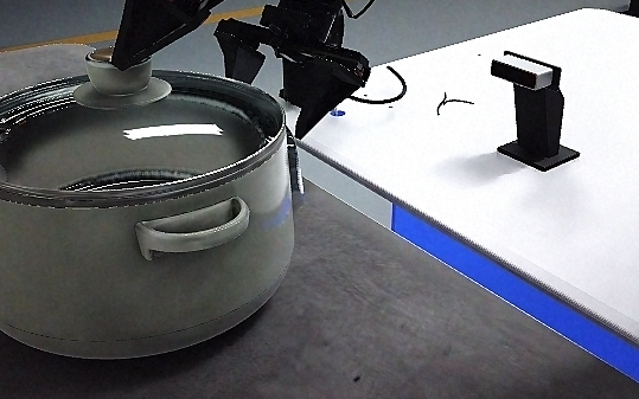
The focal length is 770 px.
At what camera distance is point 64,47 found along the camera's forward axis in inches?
47.24

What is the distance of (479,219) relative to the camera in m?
0.717

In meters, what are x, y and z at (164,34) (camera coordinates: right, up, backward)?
(-0.098, 0.104, -0.483)

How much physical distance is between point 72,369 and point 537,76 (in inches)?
19.25

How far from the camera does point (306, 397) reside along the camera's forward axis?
509 millimetres

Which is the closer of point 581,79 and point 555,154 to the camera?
point 555,154

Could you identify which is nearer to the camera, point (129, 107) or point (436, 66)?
point (129, 107)

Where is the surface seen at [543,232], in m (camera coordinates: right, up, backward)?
(0.203, -0.030, -0.695)

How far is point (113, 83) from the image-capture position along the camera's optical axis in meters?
0.527

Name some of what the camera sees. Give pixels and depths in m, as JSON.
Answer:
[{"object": "clear glass lid", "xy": [19, 141], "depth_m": 0.499}, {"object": "pale grey-green pot", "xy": [85, 258], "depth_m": 0.474}]

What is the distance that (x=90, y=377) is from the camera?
0.524m

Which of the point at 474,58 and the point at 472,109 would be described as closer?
the point at 472,109

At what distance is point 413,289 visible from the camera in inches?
24.46

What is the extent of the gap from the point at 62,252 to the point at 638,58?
909 millimetres

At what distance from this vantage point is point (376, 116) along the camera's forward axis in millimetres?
933

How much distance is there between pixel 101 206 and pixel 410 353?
0.240m

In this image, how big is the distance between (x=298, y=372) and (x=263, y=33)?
1.200 ft

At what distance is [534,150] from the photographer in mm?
824
